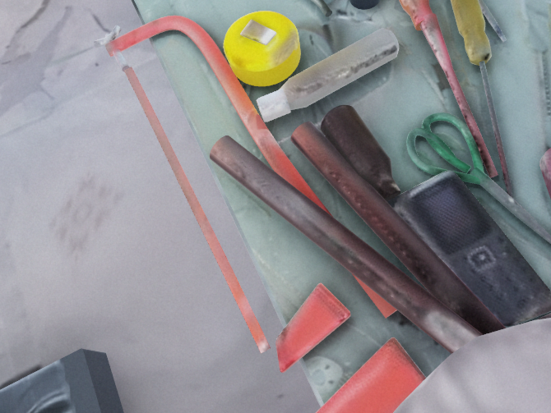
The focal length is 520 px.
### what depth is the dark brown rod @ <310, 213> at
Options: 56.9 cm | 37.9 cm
37.9 cm

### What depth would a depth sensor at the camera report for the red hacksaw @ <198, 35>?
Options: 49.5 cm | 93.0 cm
49.5 cm

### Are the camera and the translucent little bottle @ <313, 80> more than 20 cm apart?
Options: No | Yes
Yes

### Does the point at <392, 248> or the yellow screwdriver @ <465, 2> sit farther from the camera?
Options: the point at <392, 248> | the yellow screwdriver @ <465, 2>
the yellow screwdriver @ <465, 2>

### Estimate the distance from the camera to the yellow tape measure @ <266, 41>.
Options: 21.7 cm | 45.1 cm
45.1 cm

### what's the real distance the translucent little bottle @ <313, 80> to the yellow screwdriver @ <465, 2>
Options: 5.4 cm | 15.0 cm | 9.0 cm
15.0 cm

